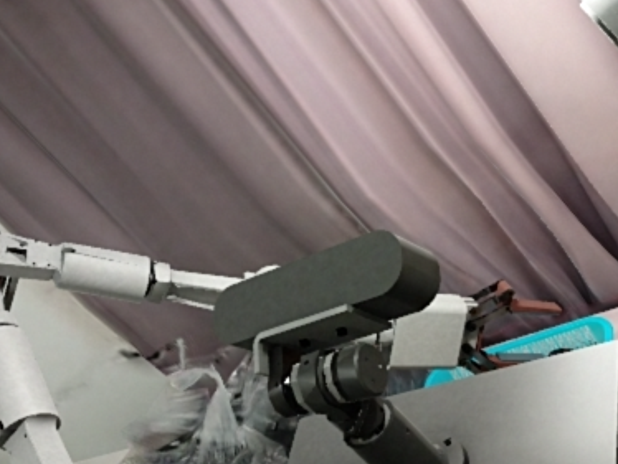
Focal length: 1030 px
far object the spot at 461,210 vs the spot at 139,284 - The spot at 461,210
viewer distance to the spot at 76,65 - 1.4 m
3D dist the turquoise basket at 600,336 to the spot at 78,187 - 0.8 m
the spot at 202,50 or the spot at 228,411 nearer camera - The spot at 202,50
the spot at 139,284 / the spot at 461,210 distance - 0.5 m
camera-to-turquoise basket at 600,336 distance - 1.4 m
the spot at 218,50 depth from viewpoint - 1.3 m
